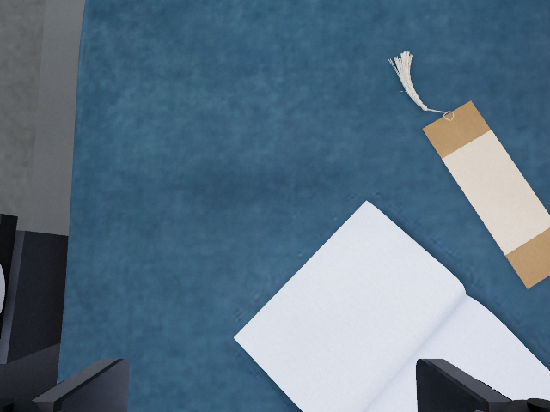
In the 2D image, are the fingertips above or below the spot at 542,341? The fingertips appear below the spot at 542,341 in the 2D image.
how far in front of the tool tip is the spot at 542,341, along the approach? 30.2 centimetres from the fingertips.
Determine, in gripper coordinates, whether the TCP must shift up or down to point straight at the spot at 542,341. It's down.
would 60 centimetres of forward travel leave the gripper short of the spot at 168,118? no
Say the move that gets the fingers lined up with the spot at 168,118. Approximately 12.2 centimetres left and 19.6 centimetres up.
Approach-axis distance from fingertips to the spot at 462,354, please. Looks like 29.2 centimetres.
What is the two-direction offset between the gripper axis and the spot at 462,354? Go 19.6 centimetres right and 6.3 centimetres down.
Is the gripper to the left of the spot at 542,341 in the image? yes
